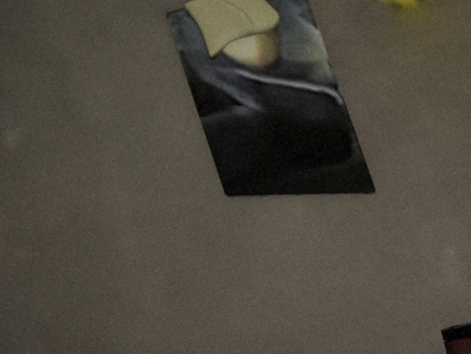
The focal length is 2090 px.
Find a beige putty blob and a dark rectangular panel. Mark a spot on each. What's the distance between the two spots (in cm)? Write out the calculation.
Beige putty blob: pixel (221, 29), depth: about 106.9 cm
Dark rectangular panel: pixel (262, 84), depth: about 106.0 cm
Gap in the image plane: about 3.5 cm
Depth gap = 106.9 - 106.0 = 0.9 cm
Distance = sqrt(gap in the image plane^2 + depth gap^2) = sqrt(3.5^2 + 0.9^2) = 3.6 cm
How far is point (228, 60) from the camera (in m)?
1.067
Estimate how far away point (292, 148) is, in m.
1.041
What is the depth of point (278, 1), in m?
1.085
